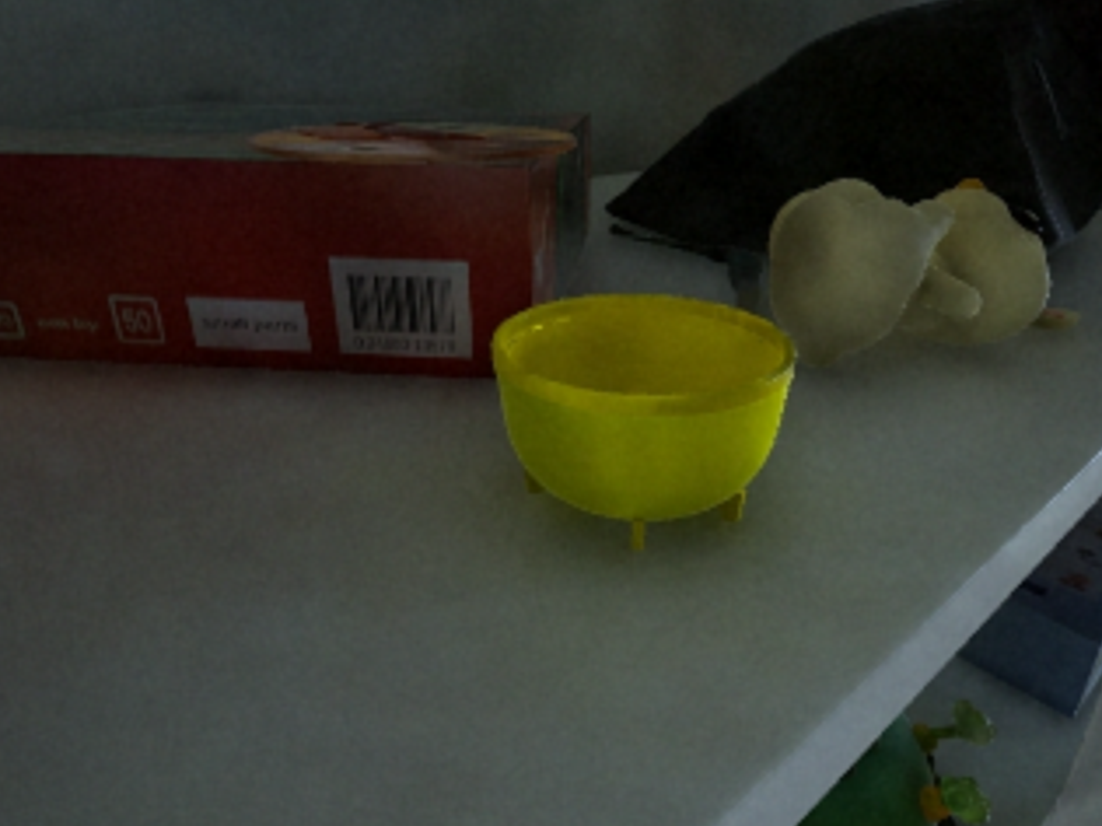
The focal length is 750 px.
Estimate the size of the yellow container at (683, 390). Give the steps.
Actual size ≈ 5.1 cm
Opposite edges: (504, 421), (779, 421)
Apparent size = 779 − 504 = 275 px
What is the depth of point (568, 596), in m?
0.129
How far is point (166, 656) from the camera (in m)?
0.115
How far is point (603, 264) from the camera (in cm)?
33.2
